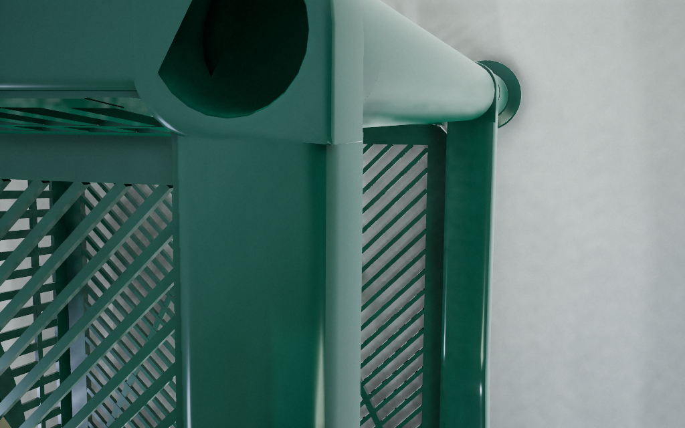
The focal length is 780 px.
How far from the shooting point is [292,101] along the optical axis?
0.07 meters

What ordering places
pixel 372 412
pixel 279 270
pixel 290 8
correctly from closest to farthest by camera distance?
pixel 279 270
pixel 290 8
pixel 372 412

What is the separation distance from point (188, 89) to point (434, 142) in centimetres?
27.0

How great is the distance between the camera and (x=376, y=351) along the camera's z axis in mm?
365

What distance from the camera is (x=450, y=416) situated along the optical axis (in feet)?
1.00

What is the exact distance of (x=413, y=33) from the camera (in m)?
0.12

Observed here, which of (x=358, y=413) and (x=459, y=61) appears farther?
(x=459, y=61)

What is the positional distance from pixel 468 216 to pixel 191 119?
8.54 inches

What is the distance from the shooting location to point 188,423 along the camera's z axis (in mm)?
83

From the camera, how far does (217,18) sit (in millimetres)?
89

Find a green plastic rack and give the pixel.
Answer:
(264, 323)

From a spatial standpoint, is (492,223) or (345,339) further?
(492,223)

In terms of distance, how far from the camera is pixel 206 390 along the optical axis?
0.266ft

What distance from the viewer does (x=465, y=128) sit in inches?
11.10

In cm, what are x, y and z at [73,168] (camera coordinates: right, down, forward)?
(-5.2, -0.9, 15.1)

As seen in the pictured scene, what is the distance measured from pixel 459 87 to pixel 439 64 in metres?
0.04

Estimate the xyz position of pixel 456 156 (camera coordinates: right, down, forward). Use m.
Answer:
(0.041, -0.021, 0.284)
